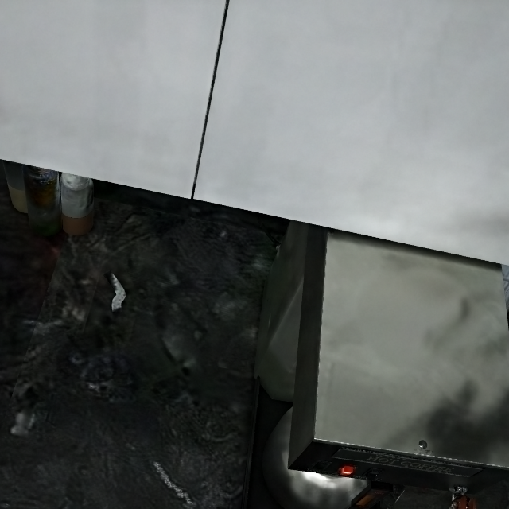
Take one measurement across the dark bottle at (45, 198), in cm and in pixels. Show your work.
True size ≈ 5.3 cm
Opposite edges: (26, 200), (60, 198)
Apparent size = sqrt((60 - 26)^2 + (200 - 198)^2) = 34 px
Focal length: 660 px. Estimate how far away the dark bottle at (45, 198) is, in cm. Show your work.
Distance = focal length * true size / apparent size = 660 * 5.3 / 34 = 102.9 cm
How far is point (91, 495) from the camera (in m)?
0.941
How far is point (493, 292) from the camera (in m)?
0.761
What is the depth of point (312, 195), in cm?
69.0
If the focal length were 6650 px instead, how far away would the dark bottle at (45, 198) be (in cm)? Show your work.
Distance = focal length * true size / apparent size = 6650 * 5.3 / 34 = 1036.6 cm
